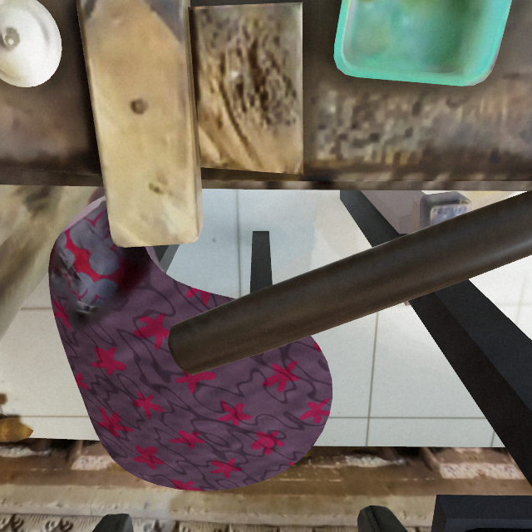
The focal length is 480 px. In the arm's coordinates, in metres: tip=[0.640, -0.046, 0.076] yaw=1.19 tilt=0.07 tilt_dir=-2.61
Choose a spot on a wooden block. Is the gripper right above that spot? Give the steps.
Wooden block: at (155, 131)
Where the gripper would land: (252, 318)
Error right in the picture ≈ -0.030 m
Error up in the picture ≈ 0.065 m
Picture right, in the arm's axes = (cos(yaw), sin(yaw)) = (cos(1.19), sin(1.19)) = (0.372, 0.928)
Picture up, in the arm's axes = (-sin(yaw), cos(yaw)) = (-0.928, 0.372)
Move = error right · picture right + error up · picture up = -0.030 · (0.372, 0.928) + 0.065 · (-0.928, 0.372) = (-0.071, -0.004) m
New position = tip + move = (0.640, -0.046) + (-0.071, -0.004) = (0.569, -0.050) m
Length of the move = √((-0.071)² + (-0.004)²) = 0.071 m
Lined up (within 0.02 m)? 0.071 ≥ 0.02, so no
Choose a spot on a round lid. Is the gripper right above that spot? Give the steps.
Round lid: at (12, 30)
Where the gripper would land: (252, 318)
Error right in the picture ≈ -0.074 m
Error up in the picture ≈ 0.094 m
Picture right, in the arm's axes = (cos(yaw), sin(yaw)) = (cos(1.19), sin(1.19)) = (0.372, 0.928)
Picture up, in the arm's axes = (-sin(yaw), cos(yaw)) = (-0.928, 0.372)
Move = error right · picture right + error up · picture up = -0.074 · (0.372, 0.928) + 0.094 · (-0.928, 0.372) = (-0.115, -0.034) m
New position = tip + move = (0.640, -0.046) + (-0.115, -0.034) = (0.525, -0.080) m
Length of the move = √((-0.115)² + (-0.034)²) = 0.120 m
Lined up (within 0.02 m)? 0.120 ≥ 0.02, so no
